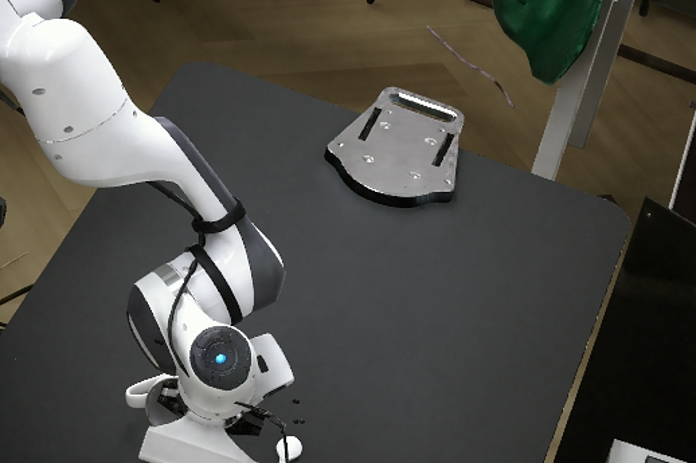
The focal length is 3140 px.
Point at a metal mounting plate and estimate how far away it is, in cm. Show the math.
Location: (407, 137)
Opposite edges: (342, 130), (455, 168)
Apparent span = sqrt((455 - 342)**2 + (168 - 130)**2) = 119 px
Actual span ~ 17.0 cm
Distance = focal length * actual span / apparent span = 3140 * 17.0 / 119 = 448.6 cm
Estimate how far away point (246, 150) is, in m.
4.426
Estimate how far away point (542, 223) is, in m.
4.457
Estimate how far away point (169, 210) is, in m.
4.262
